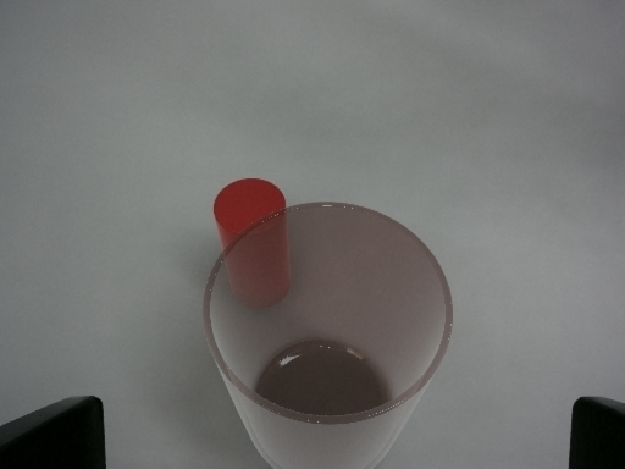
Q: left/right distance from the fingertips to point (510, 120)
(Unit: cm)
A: right by 11.1 cm
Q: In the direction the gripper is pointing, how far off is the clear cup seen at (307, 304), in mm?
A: ~95 mm
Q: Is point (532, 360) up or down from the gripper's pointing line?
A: down
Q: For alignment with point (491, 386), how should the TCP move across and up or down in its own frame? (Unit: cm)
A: right by 6.9 cm; down by 3.4 cm
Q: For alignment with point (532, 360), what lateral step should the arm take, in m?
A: right by 0.089 m
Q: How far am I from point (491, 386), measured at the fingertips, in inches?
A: ~5.2 in
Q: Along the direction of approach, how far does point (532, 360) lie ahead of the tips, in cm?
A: ~11.5 cm
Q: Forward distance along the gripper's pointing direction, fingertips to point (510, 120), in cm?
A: ~21.7 cm
